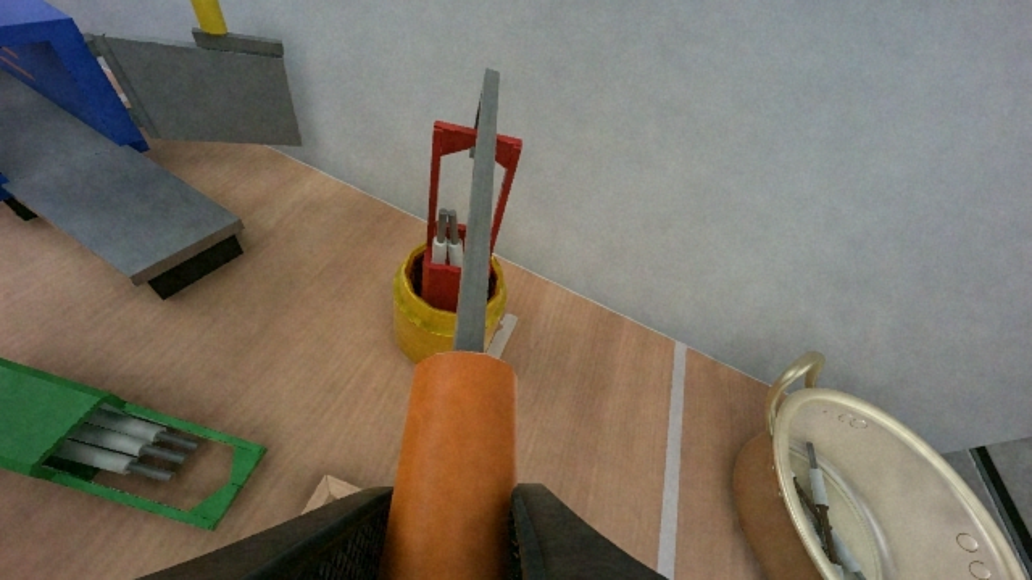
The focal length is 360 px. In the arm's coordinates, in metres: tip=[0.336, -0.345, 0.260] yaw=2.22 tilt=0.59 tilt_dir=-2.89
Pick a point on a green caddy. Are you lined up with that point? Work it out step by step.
Green caddy: at (31, 392)
Spot straight below the gripper: (418, 550)
Gap right in the picture ≈ -0.195 m
Gap up in the picture ≈ 0.060 m
Picture right, in the arm's axes = (cos(yaw), sin(yaw)) = (cos(2.22), sin(2.22)) = (-0.605, 0.797)
Picture up, in the arm's axes = (-sin(yaw), cos(yaw)) = (-0.797, -0.605)
Move = gap right · picture right + gap up · picture up = -0.195 · (-0.605, 0.797) + 0.060 · (-0.797, -0.605) = (0.070, -0.192) m
Goal = tip + move = (0.336, -0.345) + (0.070, -0.192) = (0.406, -0.537) m
Length of the move = √(0.070² + (-0.192)²) = 0.204 m
Lined up (within 0.02 m)? 0.204 ≥ 0.02, so no
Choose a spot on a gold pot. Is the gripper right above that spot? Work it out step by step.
Gold pot: at (940, 517)
Spot straight below the gripper: (418, 550)
Gap right in the picture ≈ 0.360 m
Gap up in the picture ≈ 0.022 m
Picture right, in the arm's axes = (cos(yaw), sin(yaw)) = (cos(2.22), sin(2.22)) = (-0.605, 0.797)
Picture up, in the arm's axes = (-sin(yaw), cos(yaw)) = (-0.797, -0.605)
Move = gap right · picture right + gap up · picture up = 0.360 · (-0.605, 0.797) + 0.022 · (-0.797, -0.605) = (-0.235, 0.274) m
Goal = tip + move = (0.336, -0.345) + (-0.235, 0.274) = (0.101, -0.071) m
Length of the move = √((-0.235)² + 0.274²) = 0.361 m
Lined up (within 0.02 m)? 0.361 ≥ 0.02, so no
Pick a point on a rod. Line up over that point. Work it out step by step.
Rod: at (110, 461)
Spot straight below the gripper: (418, 550)
Gap right in the picture ≈ -0.163 m
Gap up in the picture ≈ 0.036 m
Picture right, in the arm's axes = (cos(yaw), sin(yaw)) = (cos(2.22), sin(2.22)) = (-0.605, 0.797)
Picture up, in the arm's axes = (-sin(yaw), cos(yaw)) = (-0.797, -0.605)
Move = gap right · picture right + gap up · picture up = -0.163 · (-0.605, 0.797) + 0.036 · (-0.797, -0.605) = (0.070, -0.152) m
Goal = tip + move = (0.336, -0.345) + (0.070, -0.152) = (0.406, -0.497) m
Length of the move = √(0.070² + (-0.152)²) = 0.167 m
Lined up before the move (within 0.02 m)? 0.167 ≥ 0.02, so no
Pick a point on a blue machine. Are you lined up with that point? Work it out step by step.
Blue machine: at (78, 124)
Spot straight below the gripper: (418, 550)
Gap right in the picture ≈ -0.301 m
Gap up in the picture ≈ 0.262 m
Picture right, in the arm's axes = (cos(yaw), sin(yaw)) = (cos(2.22), sin(2.22)) = (-0.605, 0.797)
Picture up, in the arm's axes = (-sin(yaw), cos(yaw)) = (-0.797, -0.605)
Move = gap right · picture right + gap up · picture up = -0.301 · (-0.605, 0.797) + 0.262 · (-0.797, -0.605) = (-0.027, -0.398) m
Goal = tip + move = (0.336, -0.345) + (-0.027, -0.398) = (0.309, -0.743) m
Length of the move = √((-0.027)² + (-0.398)²) = 0.399 m
Lined up (within 0.02 m)? 0.399 ≥ 0.02, so no
